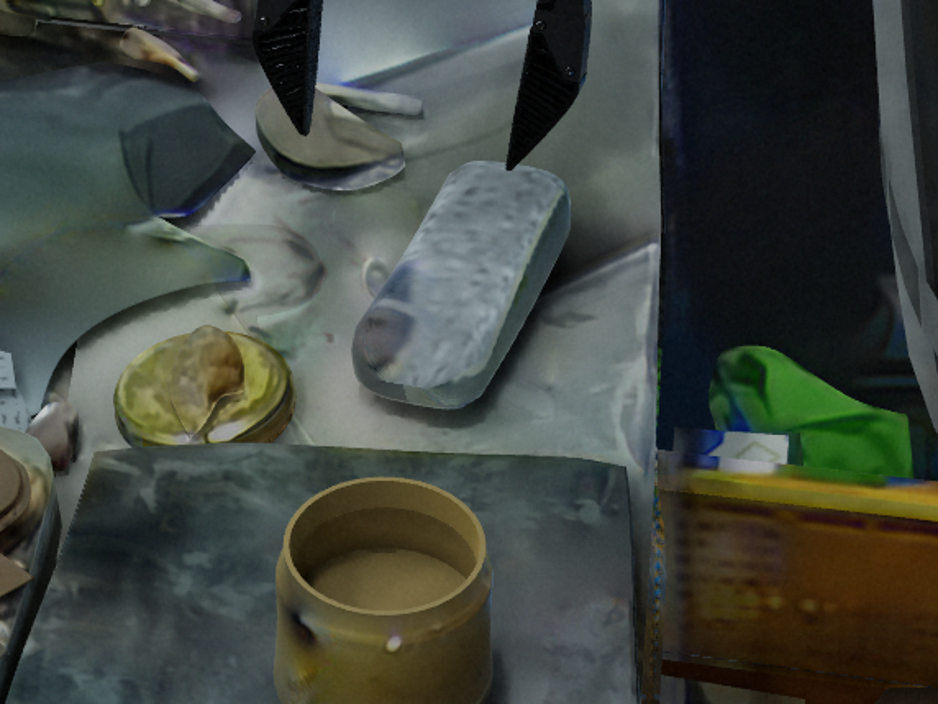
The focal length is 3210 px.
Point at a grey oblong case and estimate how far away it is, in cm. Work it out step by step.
Pixel: (496, 265)
Endpoints: (406, 249), (524, 320)
Span in pixels = √((524 - 406)² + (320 - 249)²) = 138 px
Actual span ≈ 6.7 cm
Distance from the camera = focal length · actual span / span in pixels = 3210 · 6.7 / 138 = 155.8 cm
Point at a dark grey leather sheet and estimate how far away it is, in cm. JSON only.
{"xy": [79, 240], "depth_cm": 156.3}
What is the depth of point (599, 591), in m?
1.34
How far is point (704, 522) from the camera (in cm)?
207.0
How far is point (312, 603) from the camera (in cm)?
123.2
